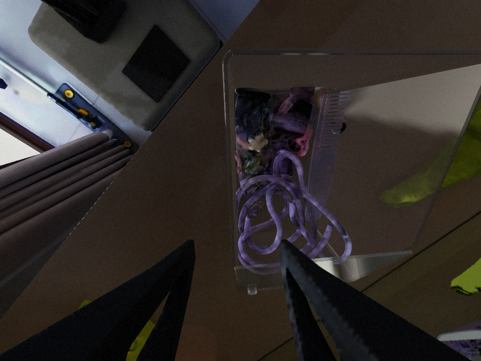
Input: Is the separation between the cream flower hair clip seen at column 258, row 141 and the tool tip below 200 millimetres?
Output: Yes.
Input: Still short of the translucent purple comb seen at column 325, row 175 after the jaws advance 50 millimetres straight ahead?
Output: Yes.
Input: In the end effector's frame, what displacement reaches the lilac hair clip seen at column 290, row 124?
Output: Right 49 millimetres, up 57 millimetres, forward 104 millimetres.
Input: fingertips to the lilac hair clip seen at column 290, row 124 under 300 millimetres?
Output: Yes.
